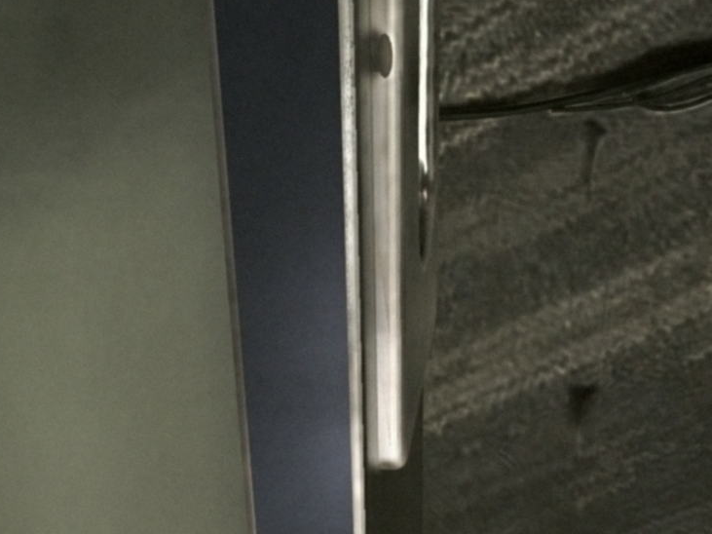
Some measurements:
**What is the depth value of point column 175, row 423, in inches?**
10.1

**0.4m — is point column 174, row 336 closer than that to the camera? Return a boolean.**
true

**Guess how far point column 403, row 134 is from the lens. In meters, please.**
0.159

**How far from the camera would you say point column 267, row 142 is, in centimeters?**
14.7

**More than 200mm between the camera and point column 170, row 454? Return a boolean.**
true

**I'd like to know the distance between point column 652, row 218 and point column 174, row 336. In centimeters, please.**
73.6

